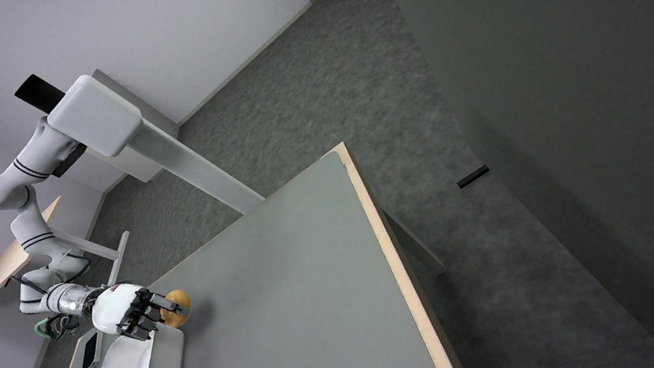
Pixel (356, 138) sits 80.6 inches from the camera.
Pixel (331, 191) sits 29.8 inches from the camera.
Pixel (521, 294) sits 43.3 inches from the camera.
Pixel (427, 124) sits 68.8 inches from the camera.
